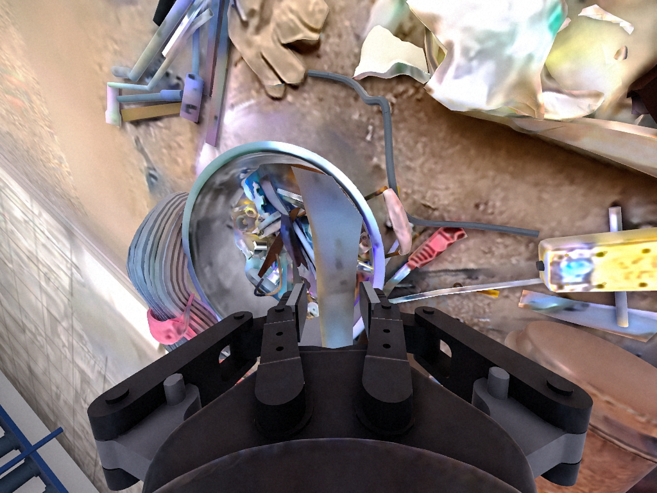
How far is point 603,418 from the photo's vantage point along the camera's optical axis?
0.685 ft

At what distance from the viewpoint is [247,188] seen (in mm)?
390

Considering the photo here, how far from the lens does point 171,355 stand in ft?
0.26

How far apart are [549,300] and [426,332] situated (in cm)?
34.8

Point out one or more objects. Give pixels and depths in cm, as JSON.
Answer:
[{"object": "bent flat metal bar", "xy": [337, 237], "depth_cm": 14.3}, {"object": "long flat bar", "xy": [217, 98], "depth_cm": 43.3}, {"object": "cream jagged scrap", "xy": [387, 47], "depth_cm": 31.3}]

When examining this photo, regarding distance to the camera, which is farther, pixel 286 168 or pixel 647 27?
pixel 286 168

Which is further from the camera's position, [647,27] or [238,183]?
[238,183]

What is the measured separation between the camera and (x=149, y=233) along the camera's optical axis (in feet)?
1.19

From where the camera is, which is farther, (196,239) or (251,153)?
(196,239)

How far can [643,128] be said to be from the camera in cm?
18.0

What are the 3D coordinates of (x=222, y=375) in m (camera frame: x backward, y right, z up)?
(-0.096, -0.045, -0.055)

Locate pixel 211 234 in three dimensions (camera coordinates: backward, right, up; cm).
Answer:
(-40.0, -20.8, 2.1)

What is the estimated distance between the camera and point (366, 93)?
27.7cm

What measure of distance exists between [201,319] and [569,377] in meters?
0.46

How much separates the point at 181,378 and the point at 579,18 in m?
0.34

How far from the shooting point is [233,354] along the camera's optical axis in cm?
10.4

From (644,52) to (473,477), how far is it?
31.2cm

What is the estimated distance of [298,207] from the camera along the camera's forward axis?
0.33 metres
